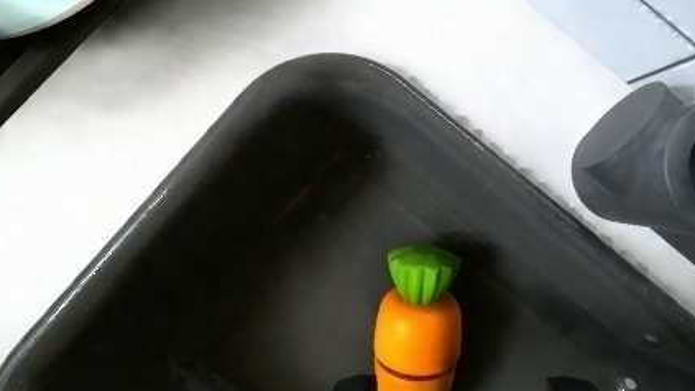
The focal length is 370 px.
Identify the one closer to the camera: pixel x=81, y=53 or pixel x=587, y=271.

pixel x=587, y=271

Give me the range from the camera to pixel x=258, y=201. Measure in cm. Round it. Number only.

17

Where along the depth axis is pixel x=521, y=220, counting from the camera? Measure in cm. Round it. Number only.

13

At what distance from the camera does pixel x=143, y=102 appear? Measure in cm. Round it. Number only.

14

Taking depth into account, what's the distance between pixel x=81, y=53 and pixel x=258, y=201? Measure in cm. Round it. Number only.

8

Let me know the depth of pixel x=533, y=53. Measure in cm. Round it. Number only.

12

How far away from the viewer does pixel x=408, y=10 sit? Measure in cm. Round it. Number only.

13

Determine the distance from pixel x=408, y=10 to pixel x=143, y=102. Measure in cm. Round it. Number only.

10

